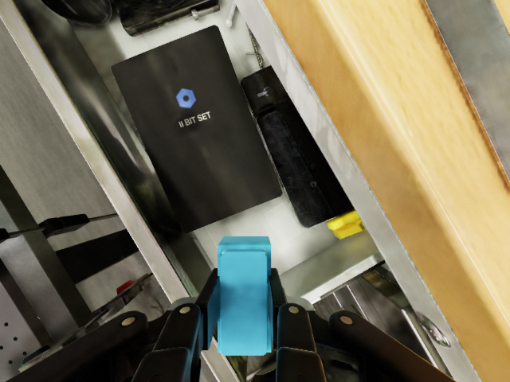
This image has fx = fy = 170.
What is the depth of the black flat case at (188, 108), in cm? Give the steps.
Actual size ~ 19.9 cm
Opposite edges: (163, 44), (230, 215)
Size in the image = sqrt((230 - 163)**2 + (215 - 44)**2) = 184 px
Distance = focal length * actual size / size in the image = 170 * 19.9 / 184 = 18.4 cm
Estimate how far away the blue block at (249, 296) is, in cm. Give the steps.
Actual size ~ 2.7 cm
Opposite edges: (219, 296), (267, 296)
Size in the image = 267 - 219 = 48 px
Distance = focal length * actual size / size in the image = 170 * 2.7 / 48 = 9.6 cm
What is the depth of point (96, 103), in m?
0.184
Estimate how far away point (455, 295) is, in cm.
9.3
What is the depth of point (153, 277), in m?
1.050
